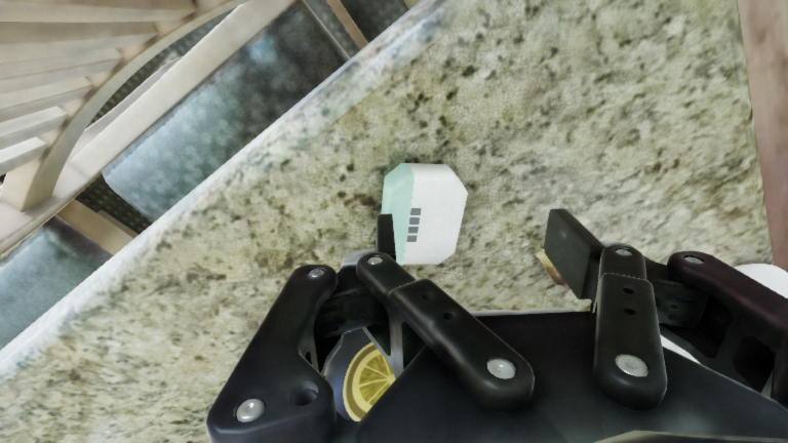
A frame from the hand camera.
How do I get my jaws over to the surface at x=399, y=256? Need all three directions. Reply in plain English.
3.0 cm to the left, 3.9 cm down and 3.9 cm forward, relative to the hand.
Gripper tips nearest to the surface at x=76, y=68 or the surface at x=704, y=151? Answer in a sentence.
Closest is the surface at x=704, y=151.
